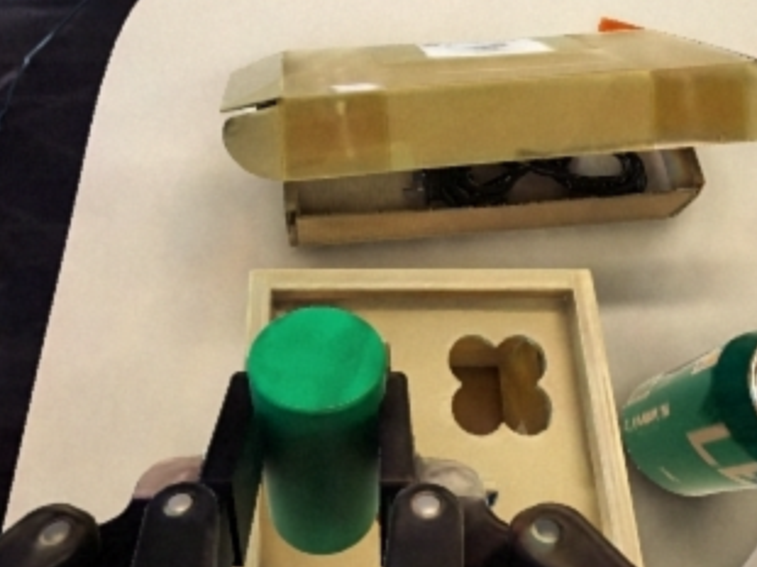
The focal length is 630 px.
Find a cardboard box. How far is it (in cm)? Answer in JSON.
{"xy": [650, 94], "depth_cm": 32.3}
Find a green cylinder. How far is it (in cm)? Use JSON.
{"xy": [323, 409], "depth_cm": 12.2}
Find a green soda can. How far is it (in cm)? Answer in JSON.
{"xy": [724, 416], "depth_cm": 26.7}
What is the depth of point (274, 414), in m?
0.13
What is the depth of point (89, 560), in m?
0.10
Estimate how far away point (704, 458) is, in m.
0.29
